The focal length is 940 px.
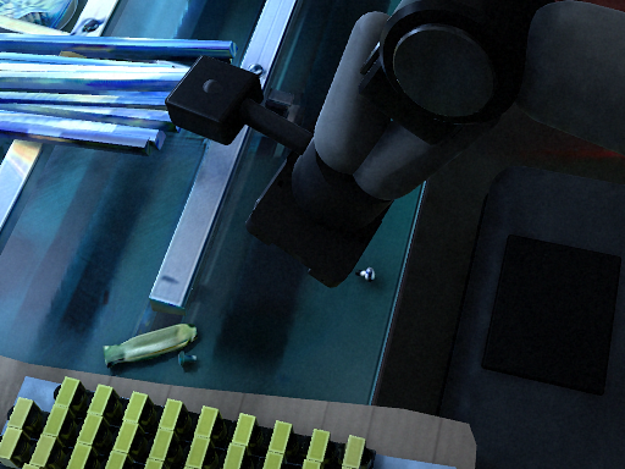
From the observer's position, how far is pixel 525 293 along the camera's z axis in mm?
1209

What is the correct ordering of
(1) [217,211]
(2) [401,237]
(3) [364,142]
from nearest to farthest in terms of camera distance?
(3) [364,142] → (1) [217,211] → (2) [401,237]

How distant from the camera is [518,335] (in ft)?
3.869

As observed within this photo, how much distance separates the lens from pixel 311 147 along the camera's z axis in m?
0.507

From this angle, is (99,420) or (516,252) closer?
(99,420)

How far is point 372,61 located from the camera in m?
0.456

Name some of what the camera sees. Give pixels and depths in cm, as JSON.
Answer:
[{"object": "metal rail", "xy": [191, 254], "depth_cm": 62.2}, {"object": "plastic tube", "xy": [60, 45], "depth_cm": 68.9}]

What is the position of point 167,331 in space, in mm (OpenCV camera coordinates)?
(-100, 67, 650)

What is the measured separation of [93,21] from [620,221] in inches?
32.17

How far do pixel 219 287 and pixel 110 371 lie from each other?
0.313 feet

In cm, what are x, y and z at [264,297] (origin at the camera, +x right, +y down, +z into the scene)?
(-3.4, 4.5, 66.5)

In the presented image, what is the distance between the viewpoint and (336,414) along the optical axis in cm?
61.3

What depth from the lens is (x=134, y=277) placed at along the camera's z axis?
2.231ft

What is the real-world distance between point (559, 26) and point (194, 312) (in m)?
0.364

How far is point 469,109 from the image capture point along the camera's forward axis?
1.320ft

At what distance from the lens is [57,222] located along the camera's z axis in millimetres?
709

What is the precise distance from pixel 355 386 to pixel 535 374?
583 millimetres

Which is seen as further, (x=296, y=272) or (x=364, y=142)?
(x=296, y=272)
